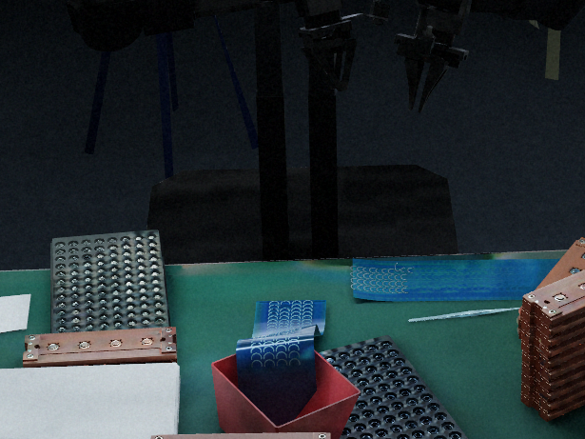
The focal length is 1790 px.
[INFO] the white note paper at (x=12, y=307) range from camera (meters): 2.42
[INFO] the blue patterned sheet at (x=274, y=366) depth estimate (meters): 2.14
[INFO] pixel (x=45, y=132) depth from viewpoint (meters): 4.36
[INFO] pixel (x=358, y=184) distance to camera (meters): 3.65
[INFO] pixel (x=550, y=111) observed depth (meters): 4.38
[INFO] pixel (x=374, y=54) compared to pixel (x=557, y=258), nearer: pixel (x=557, y=258)
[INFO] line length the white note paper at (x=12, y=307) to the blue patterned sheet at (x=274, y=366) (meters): 0.45
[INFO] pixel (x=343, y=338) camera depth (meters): 2.34
